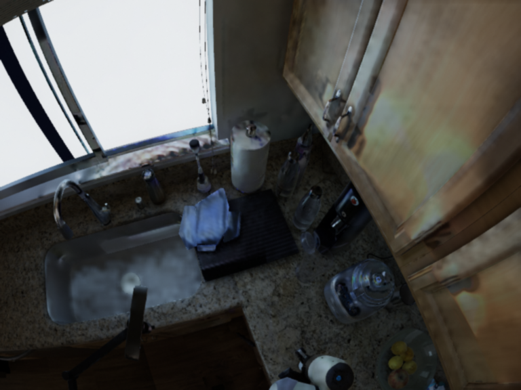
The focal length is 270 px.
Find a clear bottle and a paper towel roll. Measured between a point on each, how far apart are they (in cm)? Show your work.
Clear bottle: pixel (311, 210), depth ≈ 94.6 cm
Paper towel roll: pixel (244, 135), depth ≈ 96.9 cm
Gap in the image plane ≈ 37.2 cm
Depth gap = 96.9 - 94.6 = 2.3 cm
Total distance = √(gap in the image plane² + depth gap²) = √(37.2² + 2.3²) = 37.3 cm
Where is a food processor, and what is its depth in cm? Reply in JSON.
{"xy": [361, 295], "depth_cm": 83.1}
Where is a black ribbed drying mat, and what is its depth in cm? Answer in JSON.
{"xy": [257, 236], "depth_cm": 107.3}
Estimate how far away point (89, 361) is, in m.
0.497
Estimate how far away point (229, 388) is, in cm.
145.5
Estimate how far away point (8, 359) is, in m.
0.701
